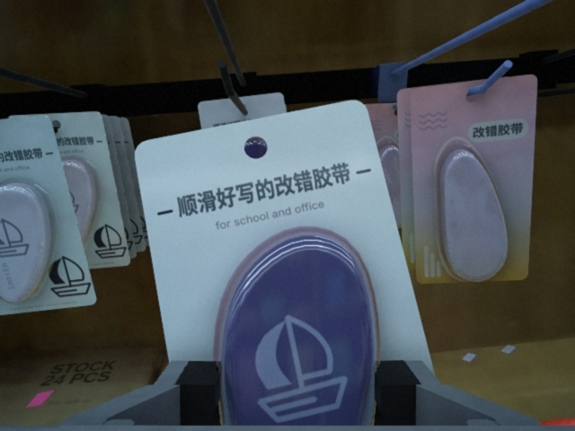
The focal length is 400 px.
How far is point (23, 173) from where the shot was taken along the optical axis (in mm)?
253

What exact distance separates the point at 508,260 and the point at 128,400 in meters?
0.262

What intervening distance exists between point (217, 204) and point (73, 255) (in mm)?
197

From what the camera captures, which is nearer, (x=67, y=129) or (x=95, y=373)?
(x=67, y=129)

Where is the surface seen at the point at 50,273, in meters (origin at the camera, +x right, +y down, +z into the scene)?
(-0.161, 0.039, 0.273)

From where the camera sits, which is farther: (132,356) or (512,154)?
(132,356)

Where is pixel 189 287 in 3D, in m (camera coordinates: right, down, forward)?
(-0.029, 0.021, 0.116)

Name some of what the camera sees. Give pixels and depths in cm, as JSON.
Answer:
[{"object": "blue display hook", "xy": [388, 84], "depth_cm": 39.8}, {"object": "black hook", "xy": [87, 97], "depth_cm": 38.1}]

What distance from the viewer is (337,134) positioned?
0.124 meters

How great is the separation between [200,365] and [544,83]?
1.474ft

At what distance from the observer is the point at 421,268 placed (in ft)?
0.926

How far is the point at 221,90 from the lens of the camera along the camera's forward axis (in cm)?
39.0

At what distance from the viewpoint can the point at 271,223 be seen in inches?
4.70

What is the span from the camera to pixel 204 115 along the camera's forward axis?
340 millimetres

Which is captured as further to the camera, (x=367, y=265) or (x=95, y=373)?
(x=95, y=373)

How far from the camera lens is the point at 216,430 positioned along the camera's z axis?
0.196 ft

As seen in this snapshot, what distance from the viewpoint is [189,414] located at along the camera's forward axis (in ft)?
0.306

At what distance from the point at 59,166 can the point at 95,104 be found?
0.155 meters
